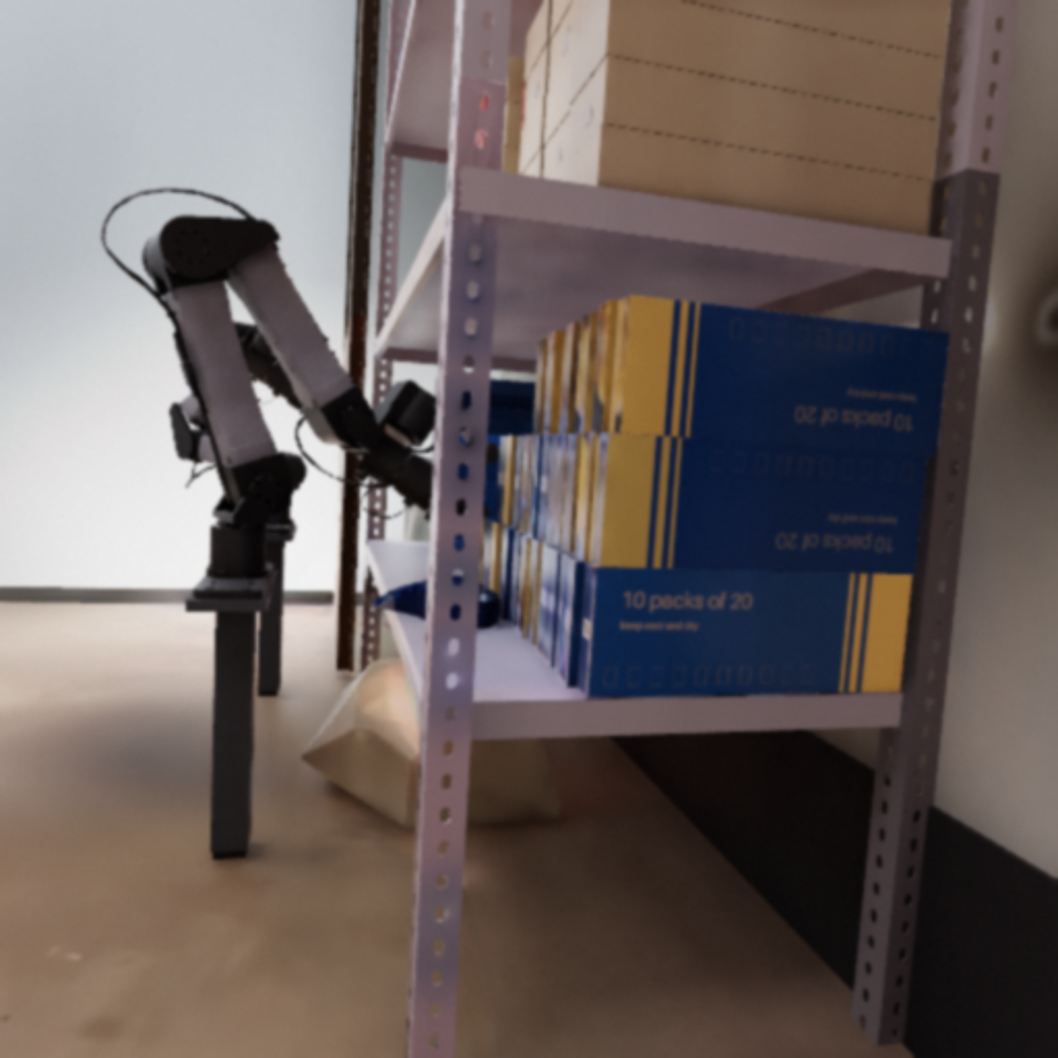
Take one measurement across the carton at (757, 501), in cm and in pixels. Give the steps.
Actual size: about 9.9 cm
Edges: (753, 569), (762, 443)
Size in pixels = sqrt((762 - 753)^2 + (569 - 443)^2) = 126 px
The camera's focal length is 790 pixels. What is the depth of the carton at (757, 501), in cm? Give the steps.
Depth = focal length * actual size / size in pixels = 790 * 9.9 / 126 = 62.1 cm
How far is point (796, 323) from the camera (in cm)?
60.7
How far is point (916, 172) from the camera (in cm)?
63.2
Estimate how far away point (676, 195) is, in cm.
58.5
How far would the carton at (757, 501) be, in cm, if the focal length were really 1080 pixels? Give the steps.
Depth = focal length * actual size / size in pixels = 1080 * 9.9 / 126 = 84.9 cm
